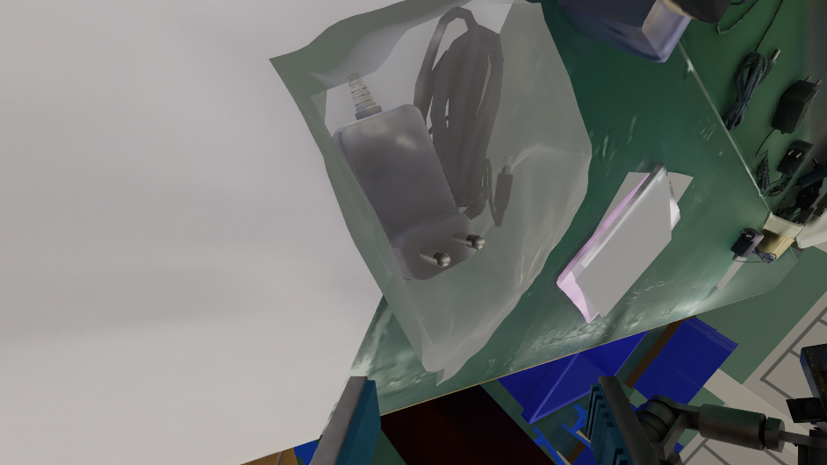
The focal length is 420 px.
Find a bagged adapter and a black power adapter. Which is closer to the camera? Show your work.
Bagged adapter: pixel (480, 158), depth: about 14.5 cm
Black power adapter: pixel (793, 118), depth: about 59.0 cm
Depths: 14.5 < 59.0
Answer: bagged adapter
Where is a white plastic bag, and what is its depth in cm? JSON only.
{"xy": [653, 220], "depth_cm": 43.1}
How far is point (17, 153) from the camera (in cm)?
11.0
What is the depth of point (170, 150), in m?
0.132
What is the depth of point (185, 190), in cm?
14.2
